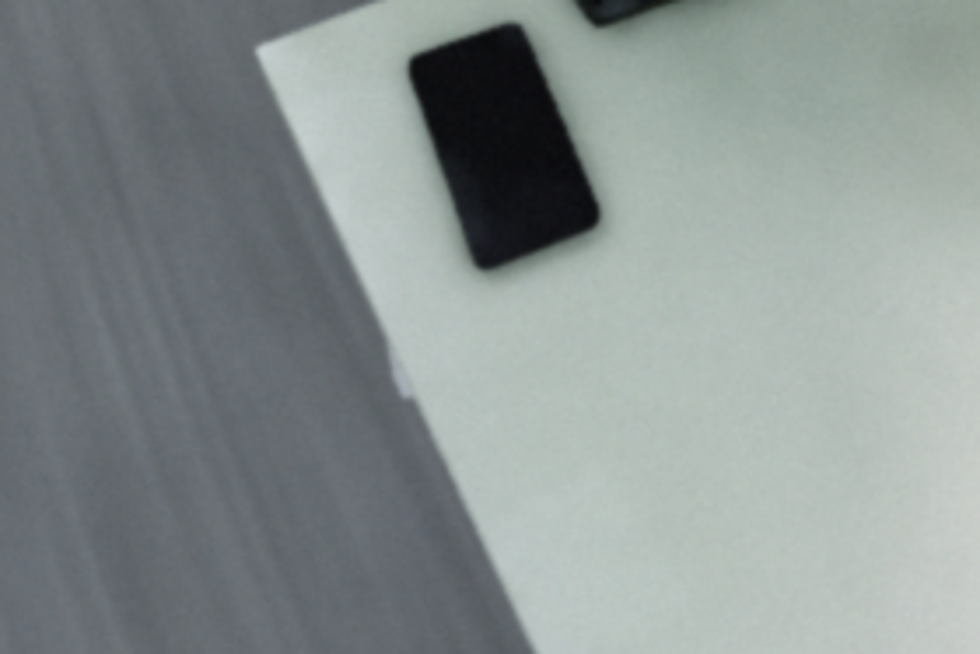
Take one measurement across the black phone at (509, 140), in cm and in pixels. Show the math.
Actual size: about 8.3 cm
Endpoints: (441, 166), (562, 121)
Apparent size = sqrt((562 - 441)^2 + (166 - 121)^2) = 129 px
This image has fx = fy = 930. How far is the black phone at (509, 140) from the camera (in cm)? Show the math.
Distance from the camera = focal length * actual size / apparent size = 930 * 8.3 / 129 = 59.8 cm
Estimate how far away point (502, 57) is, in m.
0.59
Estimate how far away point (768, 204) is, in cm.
54.5
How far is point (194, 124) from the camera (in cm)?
145.2
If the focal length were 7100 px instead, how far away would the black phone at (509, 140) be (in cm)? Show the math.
Distance from the camera = focal length * actual size / apparent size = 7100 * 8.3 / 129 = 456.8 cm
